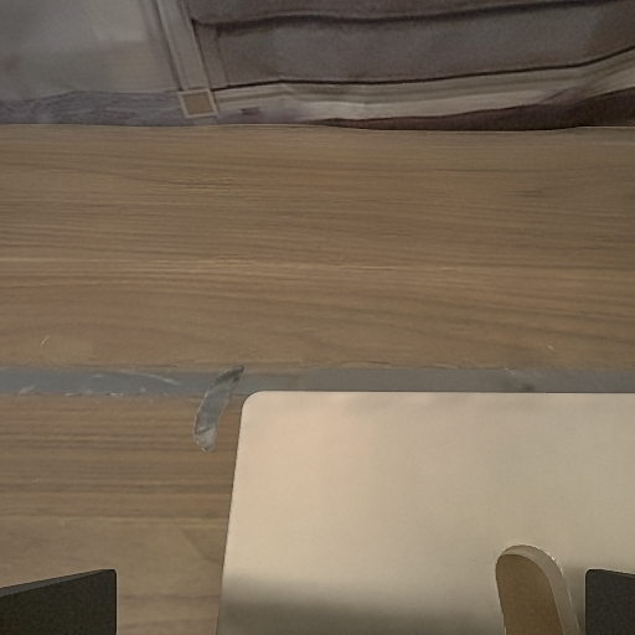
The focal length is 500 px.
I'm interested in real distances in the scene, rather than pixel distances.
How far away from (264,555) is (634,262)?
335 millimetres

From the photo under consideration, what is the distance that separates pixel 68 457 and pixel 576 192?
39.7 centimetres

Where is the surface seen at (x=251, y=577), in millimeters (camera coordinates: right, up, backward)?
(-16, -63, -123)

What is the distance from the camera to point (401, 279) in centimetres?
33.8

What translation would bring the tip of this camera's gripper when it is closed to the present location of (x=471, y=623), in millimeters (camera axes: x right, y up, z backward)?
(29, -13, -15)

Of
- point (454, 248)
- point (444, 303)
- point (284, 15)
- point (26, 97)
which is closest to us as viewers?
point (444, 303)

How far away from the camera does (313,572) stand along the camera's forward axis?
0.12 metres

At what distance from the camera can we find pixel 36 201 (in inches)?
15.47

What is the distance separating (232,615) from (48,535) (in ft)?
0.53

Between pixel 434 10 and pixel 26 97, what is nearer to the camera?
pixel 434 10

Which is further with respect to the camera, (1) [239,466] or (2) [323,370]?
(2) [323,370]

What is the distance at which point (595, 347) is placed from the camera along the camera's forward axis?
0.30m

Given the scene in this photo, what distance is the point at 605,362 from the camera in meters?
0.29

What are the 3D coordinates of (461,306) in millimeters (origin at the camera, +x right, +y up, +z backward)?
(93, 7, -323)

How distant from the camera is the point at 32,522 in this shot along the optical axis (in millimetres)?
240

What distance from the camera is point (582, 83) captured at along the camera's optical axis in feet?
1.36

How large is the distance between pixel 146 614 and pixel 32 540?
0.220 feet

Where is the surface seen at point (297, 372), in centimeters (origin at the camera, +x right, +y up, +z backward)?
(-1.2, -3.2, -29.2)

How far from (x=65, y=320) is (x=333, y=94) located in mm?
284

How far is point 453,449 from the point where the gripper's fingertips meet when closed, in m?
0.06

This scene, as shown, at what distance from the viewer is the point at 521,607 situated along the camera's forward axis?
0.577ft

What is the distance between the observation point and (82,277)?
0.34 m

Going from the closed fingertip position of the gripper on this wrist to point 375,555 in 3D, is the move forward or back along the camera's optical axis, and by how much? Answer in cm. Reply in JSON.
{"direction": "forward", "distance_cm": 2.4}

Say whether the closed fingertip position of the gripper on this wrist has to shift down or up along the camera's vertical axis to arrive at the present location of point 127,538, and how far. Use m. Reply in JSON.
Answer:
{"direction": "down", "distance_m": 0.046}

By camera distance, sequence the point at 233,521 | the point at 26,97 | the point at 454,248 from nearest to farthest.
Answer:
the point at 233,521, the point at 454,248, the point at 26,97

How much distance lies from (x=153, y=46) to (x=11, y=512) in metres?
0.35

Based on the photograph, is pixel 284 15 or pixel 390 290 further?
pixel 284 15
